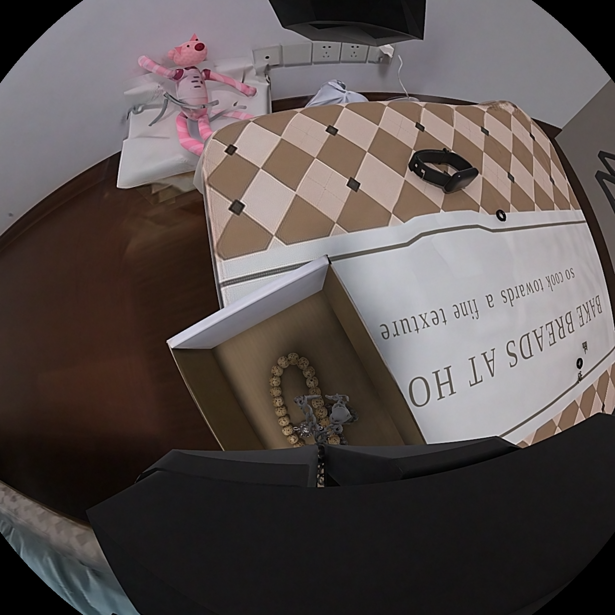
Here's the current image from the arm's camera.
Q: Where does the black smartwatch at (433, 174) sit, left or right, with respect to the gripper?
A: right
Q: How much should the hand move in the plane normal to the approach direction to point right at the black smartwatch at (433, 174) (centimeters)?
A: 13 centimeters right and 22 centimeters up
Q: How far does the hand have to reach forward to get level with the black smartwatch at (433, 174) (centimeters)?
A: 12 centimeters
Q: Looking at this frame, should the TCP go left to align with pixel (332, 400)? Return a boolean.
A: false
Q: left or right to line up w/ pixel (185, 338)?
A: left
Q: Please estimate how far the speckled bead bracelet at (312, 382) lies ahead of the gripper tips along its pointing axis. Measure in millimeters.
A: 117 millimeters
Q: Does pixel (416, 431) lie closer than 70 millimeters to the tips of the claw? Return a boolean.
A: false
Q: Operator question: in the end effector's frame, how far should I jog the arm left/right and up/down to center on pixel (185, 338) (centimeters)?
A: 8 centimeters left and 5 centimeters up
